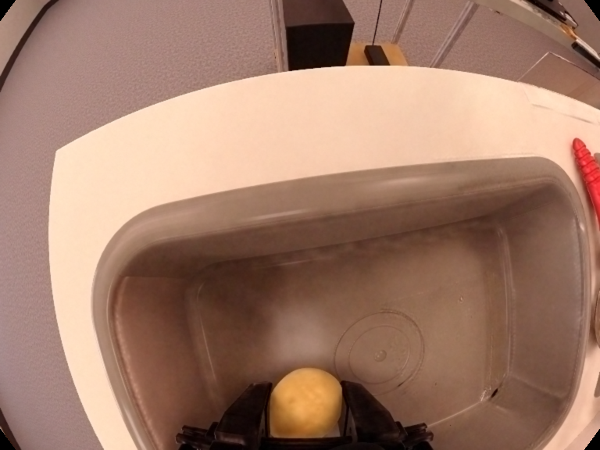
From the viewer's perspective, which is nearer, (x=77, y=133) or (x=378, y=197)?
(x=378, y=197)

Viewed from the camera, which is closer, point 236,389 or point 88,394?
point 88,394

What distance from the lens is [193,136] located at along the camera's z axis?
0.269ft

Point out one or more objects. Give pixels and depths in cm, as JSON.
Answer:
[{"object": "yellow potato", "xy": [309, 391], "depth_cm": 9.4}]

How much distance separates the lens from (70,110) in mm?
812

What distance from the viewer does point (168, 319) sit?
107mm

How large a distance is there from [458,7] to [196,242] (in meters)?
1.855

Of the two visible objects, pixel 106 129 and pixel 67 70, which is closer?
pixel 106 129

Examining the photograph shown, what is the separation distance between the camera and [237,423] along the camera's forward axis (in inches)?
2.77

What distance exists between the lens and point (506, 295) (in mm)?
130

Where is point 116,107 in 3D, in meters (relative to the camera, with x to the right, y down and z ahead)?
(-0.802, -0.513, 0.797)

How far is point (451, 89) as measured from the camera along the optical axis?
0.277 ft

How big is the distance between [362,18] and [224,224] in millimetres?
1253

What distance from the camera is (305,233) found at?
9.1 centimetres

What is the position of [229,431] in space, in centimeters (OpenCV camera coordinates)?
(-2.5, 7.4, 6.6)

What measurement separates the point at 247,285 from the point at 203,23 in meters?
1.289

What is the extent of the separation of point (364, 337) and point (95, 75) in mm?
1575

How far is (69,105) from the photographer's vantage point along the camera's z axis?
0.818 meters
